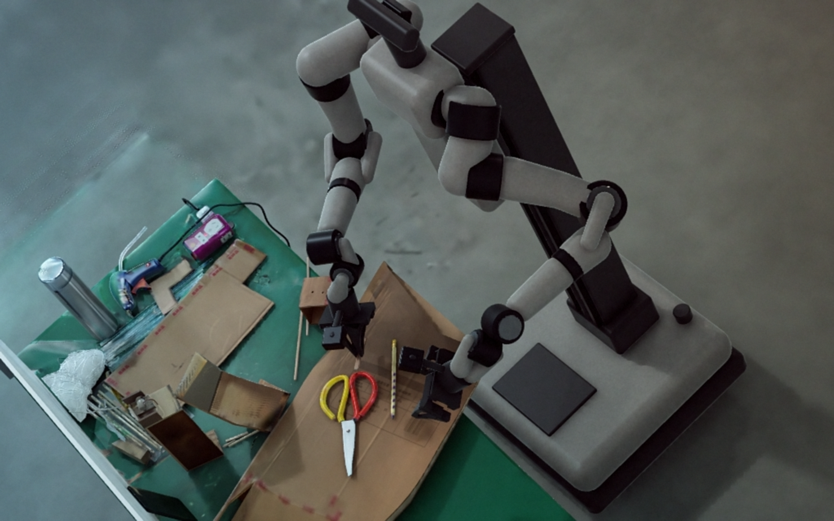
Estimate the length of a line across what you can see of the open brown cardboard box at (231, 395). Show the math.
Physical size ≈ 9.3 cm
Edges: (221, 419), (240, 376)
Size in the image = √((240 - 221)² + (419 - 376)²) = 47 px
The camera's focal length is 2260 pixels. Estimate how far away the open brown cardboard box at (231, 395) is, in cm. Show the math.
Distance = focal length · physical size / size in the image = 2260 · 9.3 / 47 = 447.2 cm
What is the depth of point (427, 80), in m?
4.09
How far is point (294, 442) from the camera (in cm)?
441.2
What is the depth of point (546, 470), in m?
4.97
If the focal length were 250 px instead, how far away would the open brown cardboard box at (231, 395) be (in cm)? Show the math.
Distance = focal length · physical size / size in the image = 250 · 9.3 / 47 = 49.5 cm
